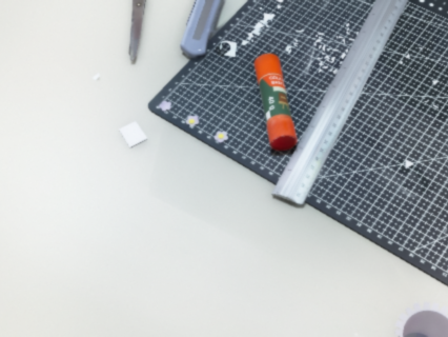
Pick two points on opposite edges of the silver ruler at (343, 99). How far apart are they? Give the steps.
Physical size ≈ 2.9 cm
Endpoints: (327, 90), (354, 105)
Size in the image = √((354 − 327)² + (105 − 90)²) = 31 px
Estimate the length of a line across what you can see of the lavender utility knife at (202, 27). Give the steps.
Physical size ≈ 2.6 cm
Endpoints: (187, 22), (211, 30)
Size in the image = √((211 − 187)² + (30 − 22)²) = 25 px
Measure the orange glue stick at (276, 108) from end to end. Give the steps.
Physical size ≈ 7.4 cm
Endpoints: (269, 73), (285, 150)
Size in the image = √((285 − 269)² + (150 − 73)²) = 79 px
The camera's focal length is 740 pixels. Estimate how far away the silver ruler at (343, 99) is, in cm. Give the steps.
Depth = focal length × physical size ÷ size in the image = 740 × 2.9 ÷ 31 = 69.2 cm
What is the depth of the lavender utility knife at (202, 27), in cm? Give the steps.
Depth = focal length × physical size ÷ size in the image = 740 × 2.6 ÷ 25 = 77.0 cm
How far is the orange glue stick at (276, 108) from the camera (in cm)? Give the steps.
Depth = focal length × physical size ÷ size in the image = 740 × 7.4 ÷ 79 = 69.3 cm
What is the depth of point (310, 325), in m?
0.587
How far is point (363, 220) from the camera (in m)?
0.631
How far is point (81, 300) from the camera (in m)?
0.609
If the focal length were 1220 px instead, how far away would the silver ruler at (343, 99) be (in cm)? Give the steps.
Depth = focal length × physical size ÷ size in the image = 1220 × 2.9 ÷ 31 = 114.1 cm
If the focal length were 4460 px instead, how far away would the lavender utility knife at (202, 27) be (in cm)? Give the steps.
Depth = focal length × physical size ÷ size in the image = 4460 × 2.6 ÷ 25 = 463.8 cm
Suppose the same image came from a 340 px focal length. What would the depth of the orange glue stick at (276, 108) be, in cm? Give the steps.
Depth = focal length × physical size ÷ size in the image = 340 × 7.4 ÷ 79 = 31.8 cm
